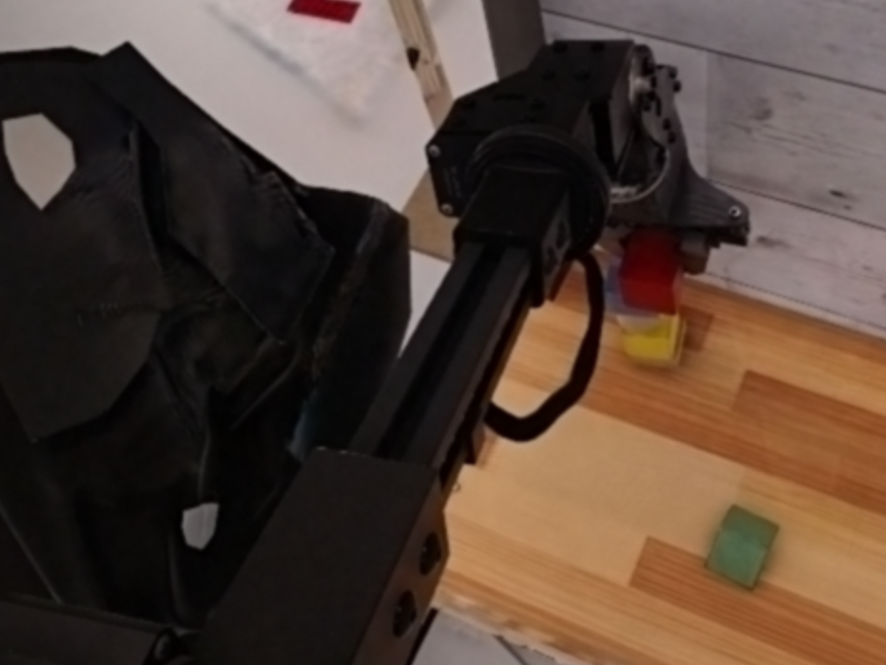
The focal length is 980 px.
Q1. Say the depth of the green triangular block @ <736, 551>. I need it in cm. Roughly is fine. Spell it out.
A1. fifty-five centimetres

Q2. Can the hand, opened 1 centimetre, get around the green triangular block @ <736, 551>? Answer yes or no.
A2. no

